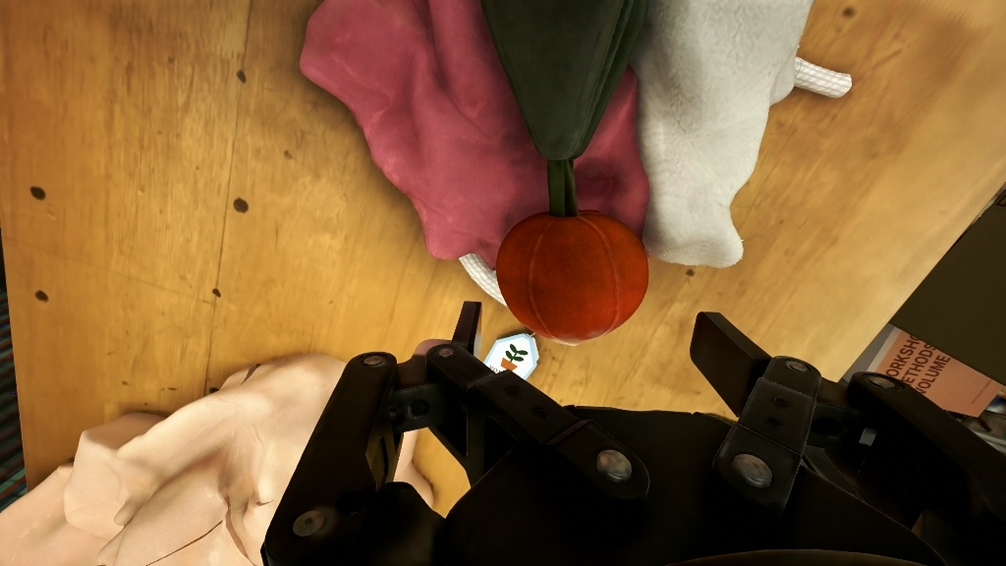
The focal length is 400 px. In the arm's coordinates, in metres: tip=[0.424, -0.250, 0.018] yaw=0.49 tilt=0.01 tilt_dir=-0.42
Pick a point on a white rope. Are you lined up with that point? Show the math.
White rope: at (819, 75)
Going straight down, the gripper lands at: (575, 297)
Gap right in the picture: about 0.131 m
Gap up in the picture: about 0.106 m
Picture right, in the arm's axes = (cos(yaw), sin(yaw)) = (cos(0.49), sin(0.49)) = (0.882, 0.471)
Picture up, in the arm's axes = (-sin(yaw), cos(yaw)) = (-0.471, 0.882)
Move = gap right * picture right + gap up * picture up = 0.131 * (0.882, 0.471) + 0.106 * (-0.471, 0.882) = (0.066, 0.155) m
Target = tip + move = (0.424, -0.250) + (0.066, 0.155) = (0.490, -0.095) m
Length of the move = sqrt(0.066^2 + 0.155^2) = 0.168 m
Lined up (within 0.02 m)? 0.168 >= 0.02, so no
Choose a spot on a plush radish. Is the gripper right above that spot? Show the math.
Plush radish: at (554, 73)
Going straight down, the gripper lands at: (575, 297)
Gap right in the picture: about -0.017 m
Gap up in the picture: about 0.095 m
Picture right, in the arm's axes = (cos(yaw), sin(yaw)) = (cos(0.49), sin(0.49)) = (0.882, 0.471)
Picture up, in the arm's axes = (-sin(yaw), cos(yaw)) = (-0.471, 0.882)
Move = gap right * picture right + gap up * picture up = -0.017 * (0.882, 0.471) + 0.095 * (-0.471, 0.882) = (-0.060, 0.076) m
Target = tip + move = (0.424, -0.250) + (-0.060, 0.076) = (0.364, -0.174) m
Length of the move = sqrt((-0.060)^2 + 0.076^2) = 0.097 m
Lined up (within 0.02 m)? 0.097 >= 0.02, so no
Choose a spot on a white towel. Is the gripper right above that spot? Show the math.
White towel: at (691, 64)
Going straight down, the gripper lands at: (575, 297)
Gap right in the picture: about 0.039 m
Gap up in the picture: about 0.101 m
Picture right, in the arm's axes = (cos(yaw), sin(yaw)) = (cos(0.49), sin(0.49)) = (0.882, 0.471)
Picture up, in the arm's axes = (-sin(yaw), cos(yaw)) = (-0.471, 0.882)
Move = gap right * picture right + gap up * picture up = 0.039 * (0.882, 0.471) + 0.101 * (-0.471, 0.882) = (-0.013, 0.107) m
Target = tip + move = (0.424, -0.250) + (-0.013, 0.107) = (0.411, -0.143) m
Length of the move = sqrt((-0.013)^2 + 0.107^2) = 0.108 m
Lined up (within 0.02 m)? 0.108 >= 0.02, so no
